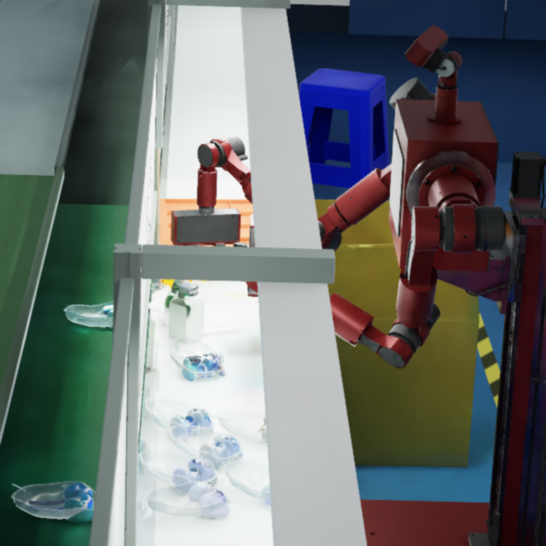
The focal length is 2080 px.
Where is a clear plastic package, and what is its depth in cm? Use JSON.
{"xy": [204, 503], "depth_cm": 379.8}
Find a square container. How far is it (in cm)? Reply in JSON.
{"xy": [190, 310], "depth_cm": 457.2}
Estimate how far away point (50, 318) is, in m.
4.722
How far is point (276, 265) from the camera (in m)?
3.053
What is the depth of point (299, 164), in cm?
362.2
